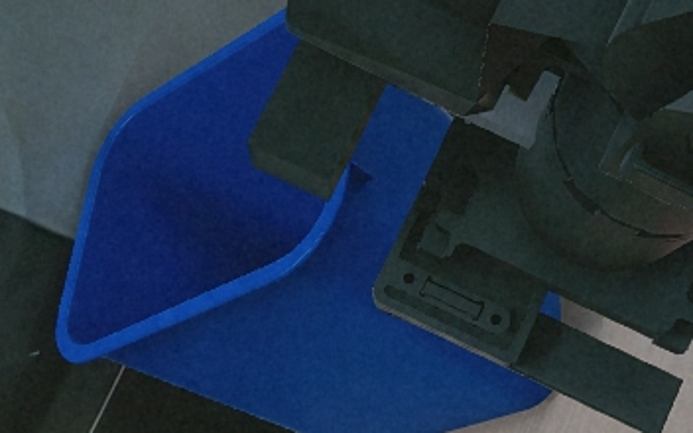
<question>Quick one: depth of pixel column 617, row 85 in cm?</question>
<answer>19 centimetres</answer>
<question>how far apart pixel column 548, row 347 and pixel column 172, row 331
(Unit: cm)</question>
<answer>32 centimetres</answer>
<question>Pixel column 548, row 347 vs pixel column 280, row 298: is the first one nearer the camera? Yes or no?</question>
<answer>yes</answer>
<question>What's the camera's distance to pixel column 172, row 331 in cm?</question>
<answer>61 centimetres</answer>
